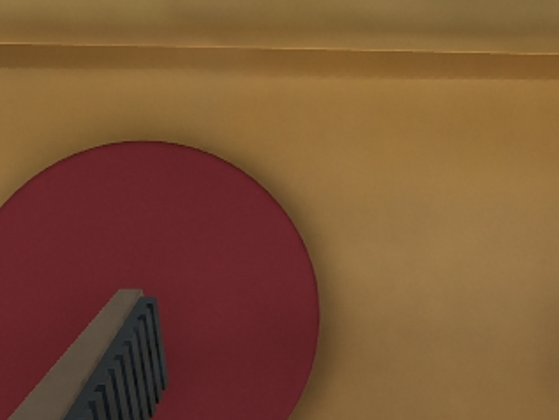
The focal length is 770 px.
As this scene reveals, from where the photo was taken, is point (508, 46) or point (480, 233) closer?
point (508, 46)

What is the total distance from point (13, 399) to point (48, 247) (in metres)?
0.037

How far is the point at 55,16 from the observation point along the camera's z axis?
0.154m

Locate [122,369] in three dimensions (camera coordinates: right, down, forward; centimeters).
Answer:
(-2.5, 2.6, 12.8)

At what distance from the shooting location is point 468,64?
7.76 inches

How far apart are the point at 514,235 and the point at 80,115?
11.6 cm

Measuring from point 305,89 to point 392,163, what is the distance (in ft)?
0.097

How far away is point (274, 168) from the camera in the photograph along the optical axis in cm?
20.0

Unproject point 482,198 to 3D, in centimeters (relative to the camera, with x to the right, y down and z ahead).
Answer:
(5.2, -0.3, 19.2)

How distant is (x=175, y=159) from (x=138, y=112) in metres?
0.018

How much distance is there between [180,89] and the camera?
0.206 metres

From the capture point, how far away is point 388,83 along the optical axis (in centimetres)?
19.9

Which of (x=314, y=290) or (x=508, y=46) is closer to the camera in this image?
(x=508, y=46)

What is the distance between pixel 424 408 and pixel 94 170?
10.1cm

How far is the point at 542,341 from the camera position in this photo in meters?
0.185

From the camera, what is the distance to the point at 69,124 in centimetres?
20.8

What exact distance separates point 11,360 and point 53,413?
91 mm

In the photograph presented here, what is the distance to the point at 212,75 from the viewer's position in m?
0.205

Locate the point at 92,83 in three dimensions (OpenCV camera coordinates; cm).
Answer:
(-4.7, -3.2, 20.9)

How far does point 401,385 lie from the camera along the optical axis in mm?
188
